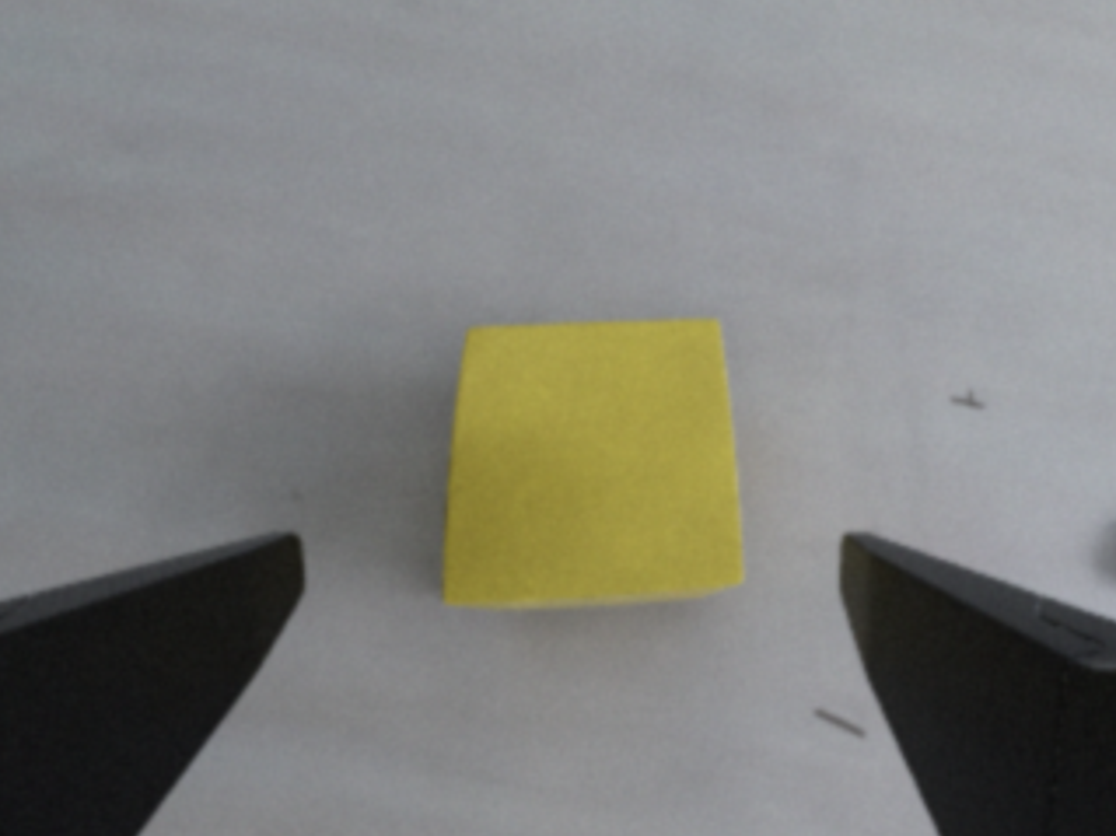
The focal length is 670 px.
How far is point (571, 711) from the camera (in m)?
0.18
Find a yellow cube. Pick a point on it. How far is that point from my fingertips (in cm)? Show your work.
Where the fingertips would meet: pixel (570, 571), depth ~ 10.9 cm
Yellow cube: pixel (589, 470), depth ~ 14.3 cm
Ahead = object depth - fingertip depth = 14.3 - 10.9 = 3.4 cm
Right of the fingertips ~ 0.0 cm
Down from the fingertips ~ -1.0 cm
Distance = sqrt(ahead**2 + right**2 + down**2) = sqrt(3.4**2 + 0.0**2 + (-1.0)**2) = 3.5 cm
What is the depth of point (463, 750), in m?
0.17
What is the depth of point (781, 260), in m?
0.23
